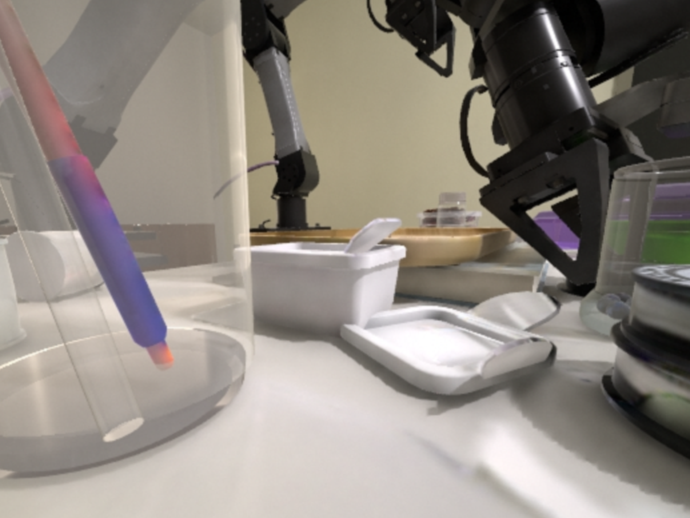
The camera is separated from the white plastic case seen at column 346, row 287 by 13.2 centimeters.
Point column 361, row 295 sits 13.4 centimeters from the camera.
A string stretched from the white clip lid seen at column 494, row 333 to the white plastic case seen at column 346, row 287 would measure 6.5 centimeters.
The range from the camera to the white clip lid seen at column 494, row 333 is 13.7 centimeters.
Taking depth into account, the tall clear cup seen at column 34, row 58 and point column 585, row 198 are 24.2 centimeters apart.
